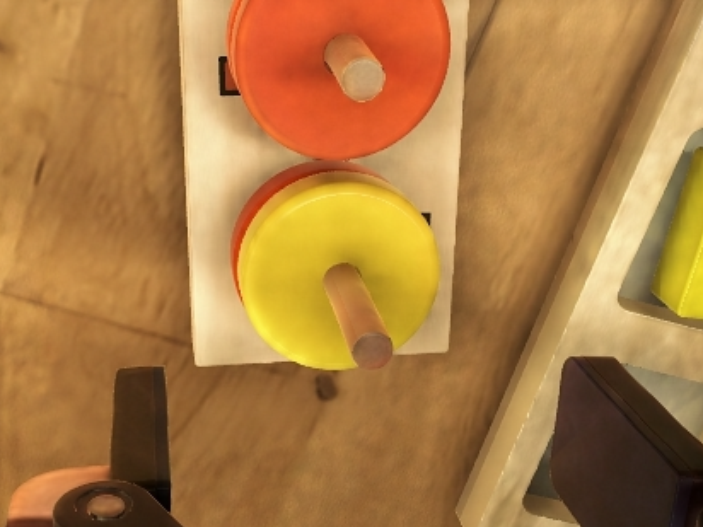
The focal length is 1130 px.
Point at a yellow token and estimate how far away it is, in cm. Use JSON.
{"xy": [301, 316], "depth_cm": 20.9}
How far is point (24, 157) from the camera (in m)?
0.227
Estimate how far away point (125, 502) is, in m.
0.121
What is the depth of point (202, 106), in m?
0.212
